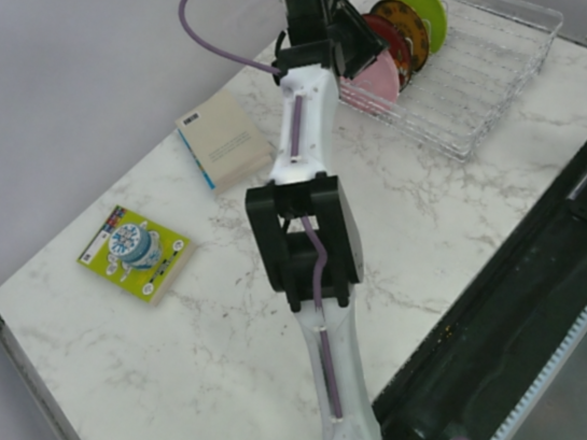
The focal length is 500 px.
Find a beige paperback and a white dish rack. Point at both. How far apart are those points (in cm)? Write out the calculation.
Beige paperback: pixel (242, 143), depth ~ 97.4 cm
White dish rack: pixel (503, 95), depth ~ 80.0 cm
Offset in the image plane ~ 45.1 cm
Depth offset = 97.4 - 80.0 = 17.4 cm
Total distance = sqrt(offset in the image plane**2 + depth offset**2) = sqrt(45.1**2 + 17.4**2) = 48.3 cm
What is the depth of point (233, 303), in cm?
85.5
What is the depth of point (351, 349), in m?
0.523
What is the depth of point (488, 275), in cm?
79.2
